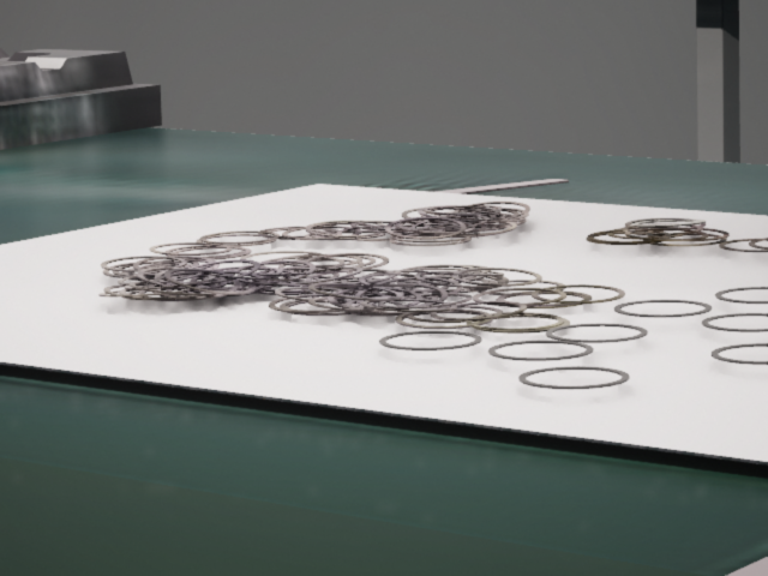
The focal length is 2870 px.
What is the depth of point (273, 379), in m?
0.478
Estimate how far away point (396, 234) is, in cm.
62.6
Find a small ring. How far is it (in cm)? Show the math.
Position in the image: (585, 346)
Opposite edges: (488, 351), (592, 351)
Apparent size = 592 - 488 = 104 px
True size ≈ 1.8 cm
Depth = focal length × true size / apparent size = 2870 × 1.8 / 104 = 49.7 cm
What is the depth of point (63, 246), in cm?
64.1
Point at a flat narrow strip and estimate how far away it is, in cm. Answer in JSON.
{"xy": [540, 184], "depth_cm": 74.7}
